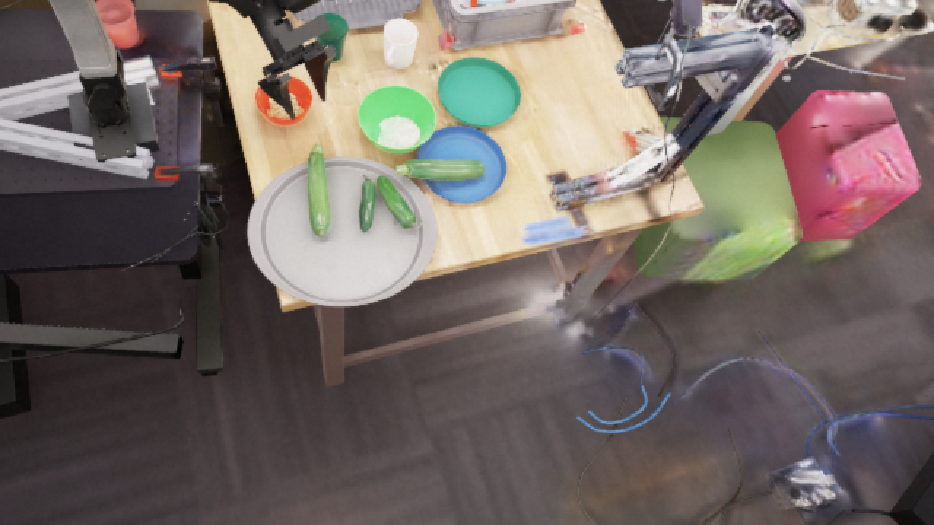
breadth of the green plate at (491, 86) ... 0.18 m
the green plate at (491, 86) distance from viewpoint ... 1.60 m
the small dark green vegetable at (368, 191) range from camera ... 1.41 m
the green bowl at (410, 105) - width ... 0.15 m
